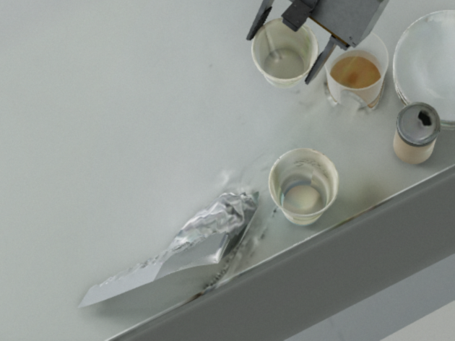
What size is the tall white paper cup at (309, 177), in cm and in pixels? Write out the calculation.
Actual size ≈ 9.3 cm
Edges: (279, 207), (329, 158)
Apparent size = √((329 - 279)² + (207 - 158)²) = 70 px
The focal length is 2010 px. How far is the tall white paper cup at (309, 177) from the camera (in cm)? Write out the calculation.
Distance = focal length × actual size / apparent size = 2010 × 9.3 / 70 = 267.0 cm
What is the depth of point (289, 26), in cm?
253.9
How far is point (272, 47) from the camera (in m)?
2.696
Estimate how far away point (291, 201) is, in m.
2.736
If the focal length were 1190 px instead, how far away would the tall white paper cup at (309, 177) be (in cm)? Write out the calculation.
Distance = focal length × actual size / apparent size = 1190 × 9.3 / 70 = 158.1 cm
